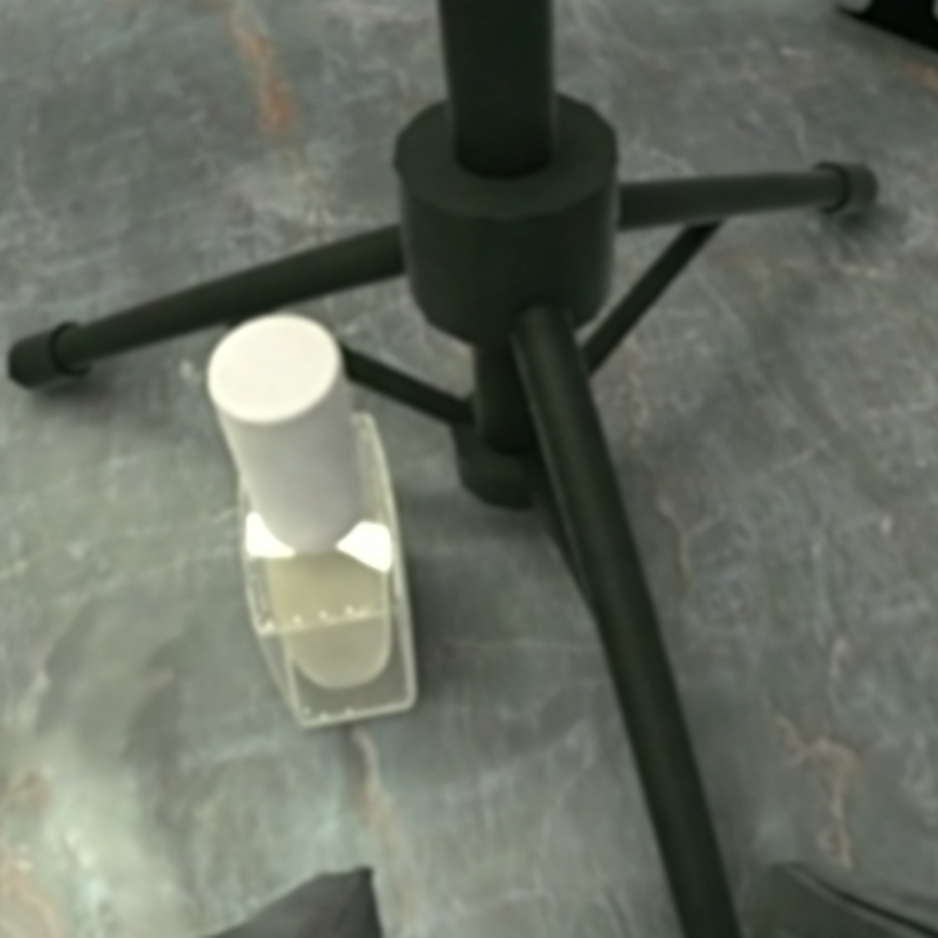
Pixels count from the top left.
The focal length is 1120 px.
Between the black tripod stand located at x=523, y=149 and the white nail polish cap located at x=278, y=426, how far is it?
42 mm.
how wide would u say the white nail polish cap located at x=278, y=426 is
15 mm.
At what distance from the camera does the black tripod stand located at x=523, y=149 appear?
123 mm.
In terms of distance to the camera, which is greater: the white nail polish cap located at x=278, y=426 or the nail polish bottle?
The nail polish bottle.
